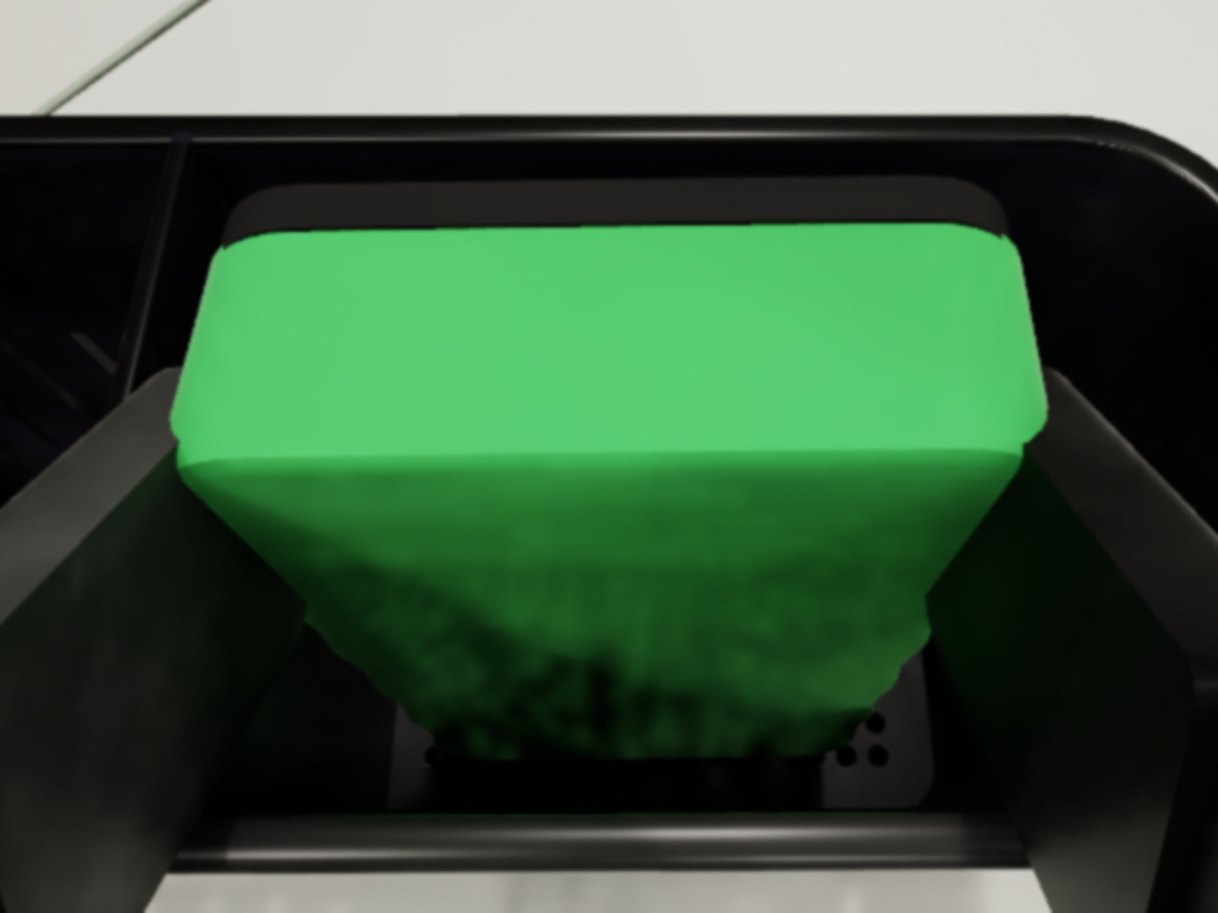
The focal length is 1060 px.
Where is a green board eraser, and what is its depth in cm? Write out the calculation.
Position in the image: (686, 495)
Opposite edges: (179, 475), (1020, 463)
Size in pixels = sqrt((1020 - 179)^2 + (475 - 463)^2) = 841 px
True size ≈ 4.8 cm
Depth = focal length * true size / size in pixels = 1060 * 4.8 / 841 = 6.0 cm
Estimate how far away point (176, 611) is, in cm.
6.1
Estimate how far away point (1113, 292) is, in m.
0.108
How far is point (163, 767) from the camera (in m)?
0.059
